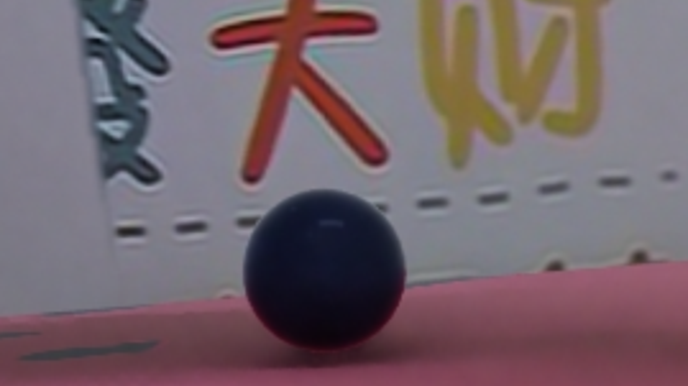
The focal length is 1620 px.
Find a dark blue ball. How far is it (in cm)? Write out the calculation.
Location: (305, 262)
Edges: (243, 269), (406, 269)
Size in the image = 406 - 243 = 163 px
True size ≈ 3.4 cm
Depth = focal length · true size / size in the image = 1620 · 3.4 / 163 = 33.8 cm
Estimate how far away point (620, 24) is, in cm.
53.3
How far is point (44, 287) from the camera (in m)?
0.546
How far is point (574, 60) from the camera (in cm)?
53.5
